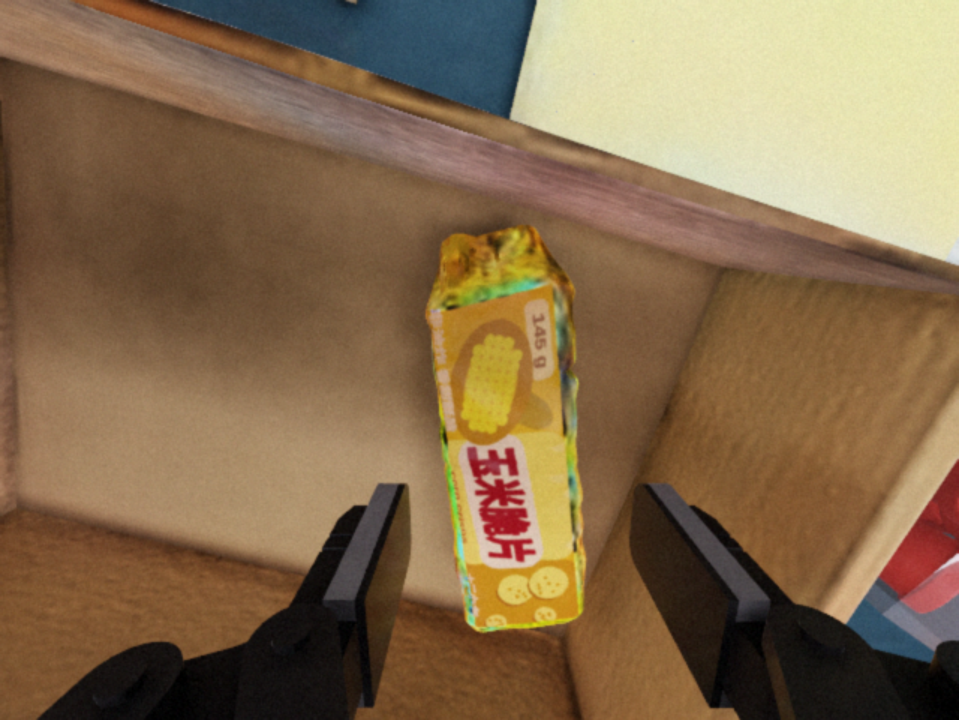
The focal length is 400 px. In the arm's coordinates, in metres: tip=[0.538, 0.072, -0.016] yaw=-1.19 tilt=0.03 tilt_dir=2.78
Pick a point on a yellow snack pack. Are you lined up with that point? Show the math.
Yellow snack pack: pixel (529, 357)
Spot straight below the gripper: (508, 414)
Error right in the picture ≈ 0.008 m
Error up in the picture ≈ 0.024 m
Picture right, in the arm's axes = (cos(yaw), sin(yaw)) = (cos(-1.19), sin(-1.19)) = (0.372, -0.928)
Picture up, in the arm's axes = (-sin(yaw), cos(yaw)) = (0.928, 0.372)
Move = error right × picture right + error up × picture up = 0.008 × (0.372, -0.928) + 0.024 × (0.928, 0.372) = (0.025, 0.002) m
Target = tip + move = (0.538, 0.072) + (0.025, 0.002) = (0.563, 0.074) m
Distance to move = √(0.025² + 0.002²) = 0.025 m
Lined up (within 0.02 m)? 0.025 ≥ 0.02, so no
